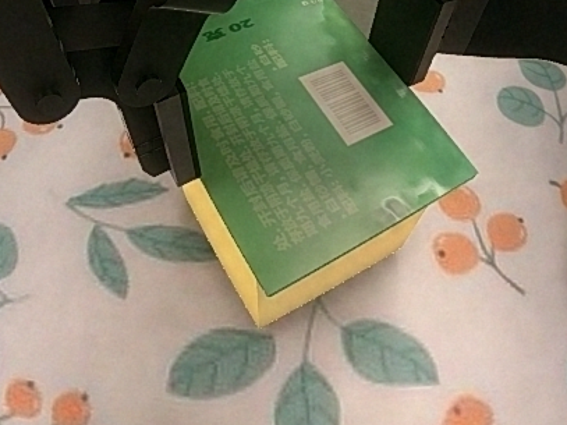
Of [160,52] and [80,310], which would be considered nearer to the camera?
[160,52]

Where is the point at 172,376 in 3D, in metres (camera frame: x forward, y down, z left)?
(0.185, 0.065, 0.045)

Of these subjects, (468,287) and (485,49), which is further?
(485,49)

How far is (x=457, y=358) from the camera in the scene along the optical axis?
19.1 cm

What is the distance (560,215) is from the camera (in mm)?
222

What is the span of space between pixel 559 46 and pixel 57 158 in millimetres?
451

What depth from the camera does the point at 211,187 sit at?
125 mm

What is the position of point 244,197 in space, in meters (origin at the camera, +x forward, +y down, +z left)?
(0.124, -0.004, 0.010)

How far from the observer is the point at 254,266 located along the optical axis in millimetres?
116

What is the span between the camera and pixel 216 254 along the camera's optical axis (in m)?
0.21

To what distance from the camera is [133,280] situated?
20.1 centimetres

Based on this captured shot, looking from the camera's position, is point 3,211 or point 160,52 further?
point 3,211

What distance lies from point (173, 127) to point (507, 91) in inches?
8.59

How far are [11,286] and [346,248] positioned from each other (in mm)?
159

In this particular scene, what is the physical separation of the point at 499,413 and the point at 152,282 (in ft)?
0.51

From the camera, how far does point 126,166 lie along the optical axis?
22.4 cm

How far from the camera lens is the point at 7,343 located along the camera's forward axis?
7.29 inches
